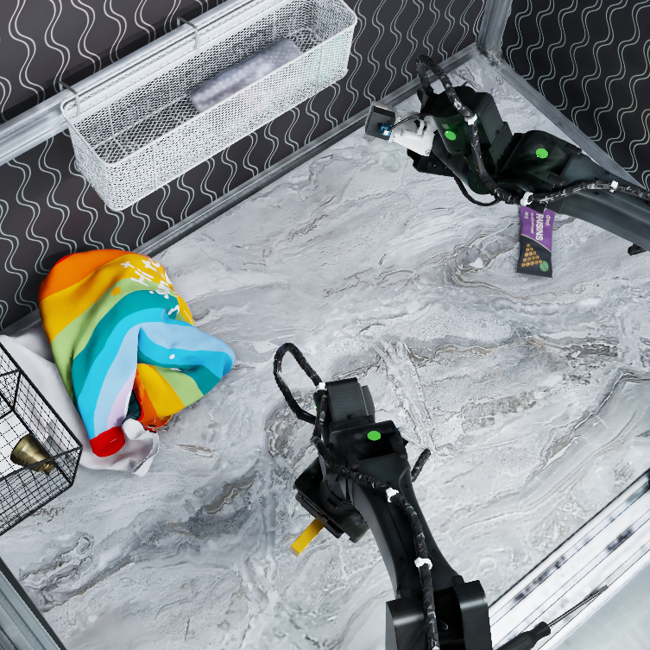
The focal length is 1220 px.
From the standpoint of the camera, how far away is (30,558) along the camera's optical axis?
157.4cm

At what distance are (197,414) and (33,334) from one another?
0.25 m

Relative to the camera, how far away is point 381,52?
1925mm

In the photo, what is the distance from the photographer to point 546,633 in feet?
5.10

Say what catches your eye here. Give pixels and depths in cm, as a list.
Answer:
- black screwdriver [518, 642]: 154.1 cm
- large black wire basket [59, 419]: 129.8 cm
- snack wrapper [539, 264]: 184.4 cm
- white mesh basket [89, 164]: 145.8 cm

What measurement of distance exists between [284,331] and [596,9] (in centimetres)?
68.5

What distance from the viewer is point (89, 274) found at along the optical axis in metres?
1.70

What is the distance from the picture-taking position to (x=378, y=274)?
71.92 inches

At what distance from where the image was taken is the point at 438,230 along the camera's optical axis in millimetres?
1874

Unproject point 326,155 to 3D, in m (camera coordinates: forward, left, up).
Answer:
(1.931, -0.003, 0.268)

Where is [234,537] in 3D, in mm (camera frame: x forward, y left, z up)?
(1608, 119, -280)

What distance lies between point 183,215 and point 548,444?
650 mm

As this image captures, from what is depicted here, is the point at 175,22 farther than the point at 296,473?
No

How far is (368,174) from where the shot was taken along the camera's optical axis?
6.292ft

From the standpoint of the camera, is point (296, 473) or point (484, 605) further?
point (296, 473)

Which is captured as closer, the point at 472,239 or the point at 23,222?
the point at 23,222

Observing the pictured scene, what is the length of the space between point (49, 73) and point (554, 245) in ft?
2.69

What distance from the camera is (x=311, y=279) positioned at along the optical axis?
5.954 feet
